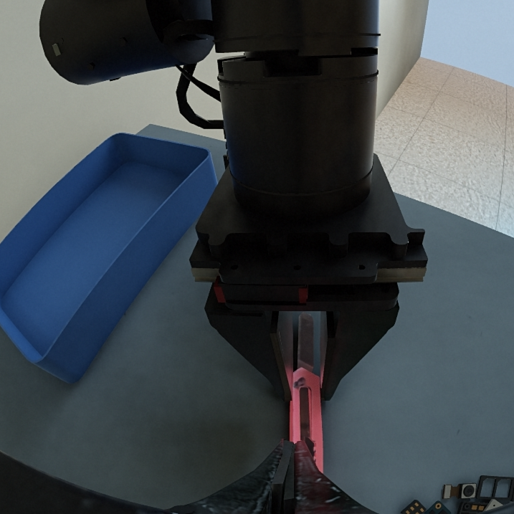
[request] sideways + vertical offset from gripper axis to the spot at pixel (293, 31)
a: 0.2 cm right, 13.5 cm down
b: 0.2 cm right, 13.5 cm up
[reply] b
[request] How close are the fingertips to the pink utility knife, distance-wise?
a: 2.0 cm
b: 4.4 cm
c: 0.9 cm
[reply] b
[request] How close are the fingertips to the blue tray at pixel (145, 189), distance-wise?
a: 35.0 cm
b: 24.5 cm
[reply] b
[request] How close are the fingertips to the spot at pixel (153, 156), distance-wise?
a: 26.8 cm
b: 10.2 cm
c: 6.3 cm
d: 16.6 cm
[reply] a
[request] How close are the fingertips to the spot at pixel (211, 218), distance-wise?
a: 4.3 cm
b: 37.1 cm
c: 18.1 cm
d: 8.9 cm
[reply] d
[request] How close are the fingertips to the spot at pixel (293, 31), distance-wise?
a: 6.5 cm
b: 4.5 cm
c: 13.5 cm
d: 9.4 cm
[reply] c
